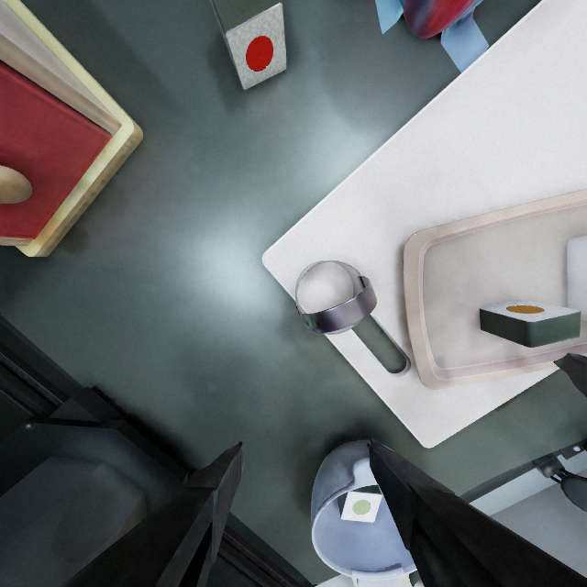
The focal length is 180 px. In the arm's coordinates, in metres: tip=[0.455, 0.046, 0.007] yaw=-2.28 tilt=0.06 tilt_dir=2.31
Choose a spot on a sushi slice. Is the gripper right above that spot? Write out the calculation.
Sushi slice: pixel (254, 23)
Where the gripper would land: (299, 350)
Gap right in the picture ≈ -0.029 m
Gap up in the picture ≈ 0.228 m
Picture right, in the arm's axes = (cos(yaw), sin(yaw)) = (cos(-2.28), sin(-2.28)) = (-0.651, -0.759)
Picture up, in the arm's axes = (-sin(yaw), cos(yaw)) = (0.759, -0.651)
Move = gap right × picture right + gap up × picture up = -0.029 × (-0.651, -0.759) + 0.228 × (0.759, -0.651) = (0.192, -0.126) m
Target = tip + move = (0.455, 0.046) + (0.192, -0.126) = (0.647, -0.080) m
Length of the move = √(0.192² + (-0.126)²) = 0.230 m
Lined up (within 0.02 m)? 0.230 ≥ 0.02, so no
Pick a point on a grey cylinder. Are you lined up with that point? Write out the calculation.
Grey cylinder: pixel (363, 286)
Where the gripper would land: (299, 350)
Gap right in the picture ≈ 0.047 m
Gap up in the picture ≈ 0.072 m
Picture right, in the arm's axes = (cos(yaw), sin(yaw)) = (cos(-2.28), sin(-2.28)) = (-0.651, -0.759)
Picture up, in the arm's axes = (-sin(yaw), cos(yaw)) = (0.759, -0.651)
Move = gap right × picture right + gap up × picture up = 0.047 × (-0.651, -0.759) + 0.072 × (0.759, -0.651) = (0.024, -0.083) m
Target = tip + move = (0.455, 0.046) + (0.024, -0.083) = (0.479, -0.037) m
Length of the move = √(0.024² + (-0.083)²) = 0.086 m
Lined up (within 0.02 m)? 0.086 ≥ 0.02, so no
